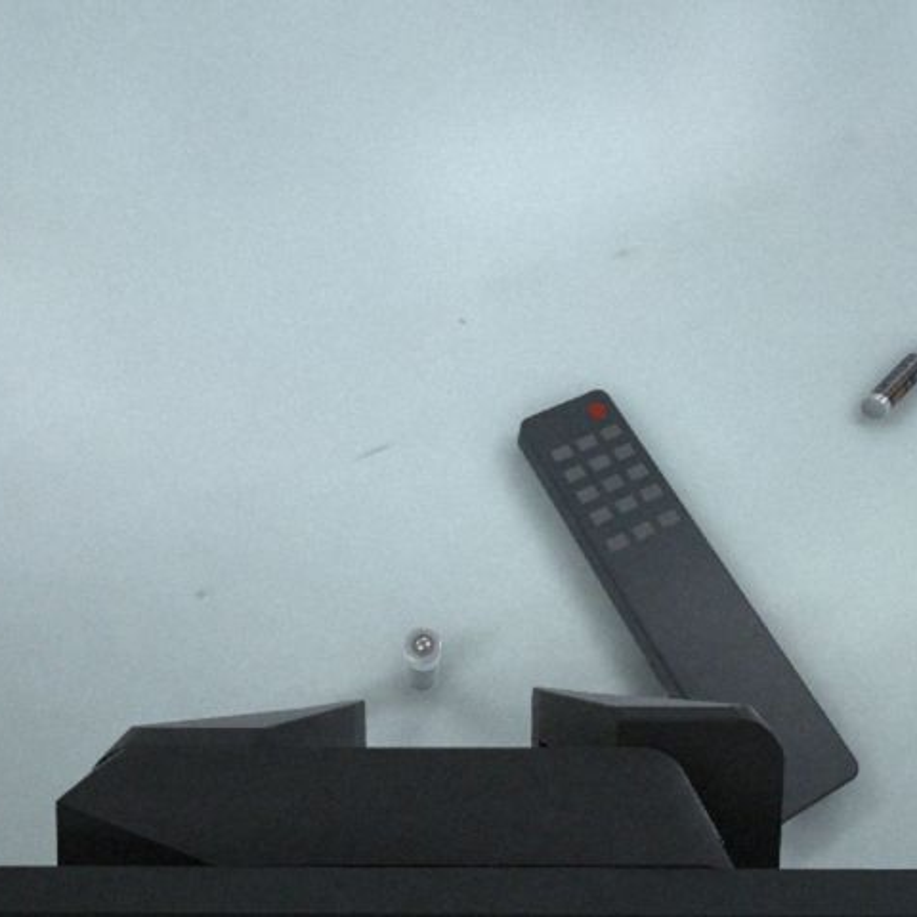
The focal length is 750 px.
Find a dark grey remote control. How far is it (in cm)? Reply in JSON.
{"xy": [728, 663], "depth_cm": 23.9}
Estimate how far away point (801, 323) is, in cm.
32.3
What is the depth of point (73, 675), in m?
0.239
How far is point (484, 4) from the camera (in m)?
0.414
